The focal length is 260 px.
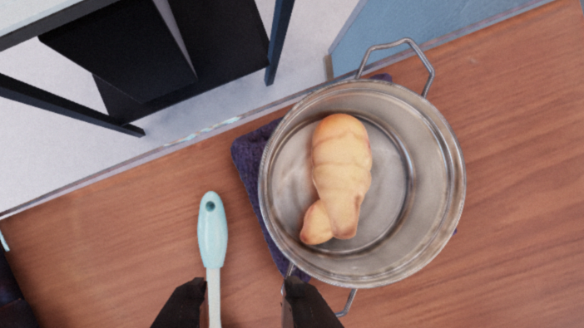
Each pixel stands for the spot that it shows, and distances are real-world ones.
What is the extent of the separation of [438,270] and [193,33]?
743mm

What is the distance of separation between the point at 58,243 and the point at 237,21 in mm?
705

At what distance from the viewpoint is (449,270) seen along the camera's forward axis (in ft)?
0.61

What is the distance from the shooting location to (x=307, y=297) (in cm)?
8.7

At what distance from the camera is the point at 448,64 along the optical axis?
0.19m

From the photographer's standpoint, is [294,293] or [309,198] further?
[309,198]

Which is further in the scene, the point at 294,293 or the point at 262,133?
the point at 262,133

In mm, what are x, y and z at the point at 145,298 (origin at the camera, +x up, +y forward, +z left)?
(-92, 150, 101)

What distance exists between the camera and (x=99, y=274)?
0.14m

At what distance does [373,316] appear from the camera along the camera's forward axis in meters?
0.18

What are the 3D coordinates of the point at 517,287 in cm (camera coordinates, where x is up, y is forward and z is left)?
(-8.4, 19.3, -14.4)

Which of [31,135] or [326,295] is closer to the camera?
[326,295]

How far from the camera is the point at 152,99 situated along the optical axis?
65.3 cm

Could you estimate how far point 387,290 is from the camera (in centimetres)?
17.8

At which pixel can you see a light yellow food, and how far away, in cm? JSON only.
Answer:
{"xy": [333, 149], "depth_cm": 14.1}

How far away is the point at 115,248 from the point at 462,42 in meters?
0.26

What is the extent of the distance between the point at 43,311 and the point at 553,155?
13.84 inches

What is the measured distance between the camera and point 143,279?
0.492ft
